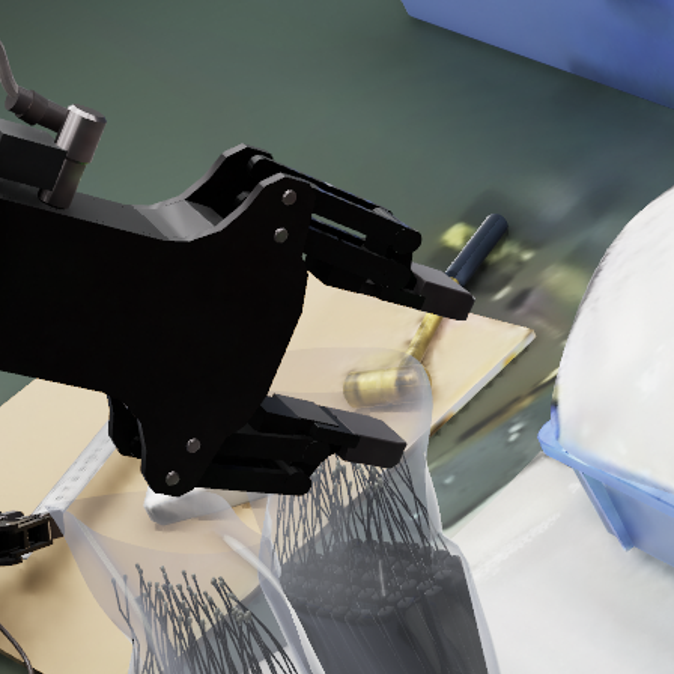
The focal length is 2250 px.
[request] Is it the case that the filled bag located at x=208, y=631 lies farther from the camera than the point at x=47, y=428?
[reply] no
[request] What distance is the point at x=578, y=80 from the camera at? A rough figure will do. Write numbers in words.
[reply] one hundred eighty centimetres
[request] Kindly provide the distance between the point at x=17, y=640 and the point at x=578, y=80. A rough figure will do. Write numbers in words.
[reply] sixty-eight centimetres
